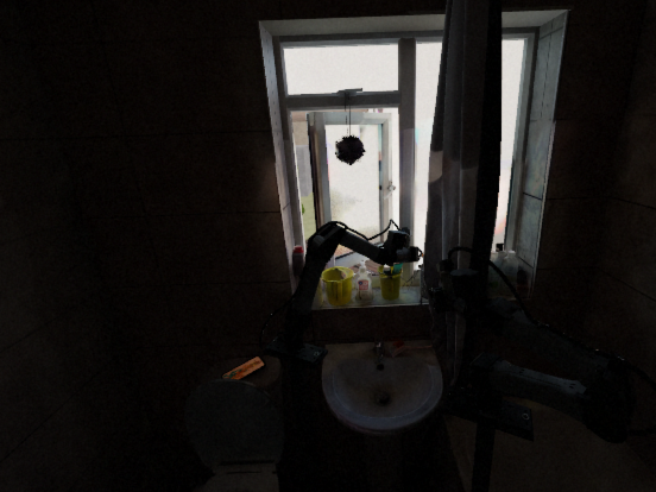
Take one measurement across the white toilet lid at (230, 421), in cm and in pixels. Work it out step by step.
Actual size ≈ 37.6 cm
Edge pixels: (185, 424), (281, 419)
Size in pixels = √((281 − 185)² + (424 − 419)²) = 96 px
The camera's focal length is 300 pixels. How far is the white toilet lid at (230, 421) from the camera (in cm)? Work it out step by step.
Depth = focal length × actual size ÷ size in pixels = 300 × 37.6 ÷ 96 = 117.5 cm
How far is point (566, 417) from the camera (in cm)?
124.6
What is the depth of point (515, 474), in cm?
121.1
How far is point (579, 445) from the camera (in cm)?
120.6
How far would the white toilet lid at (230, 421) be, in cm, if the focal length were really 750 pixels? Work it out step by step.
Depth = focal length × actual size ÷ size in pixels = 750 × 37.6 ÷ 96 = 293.8 cm
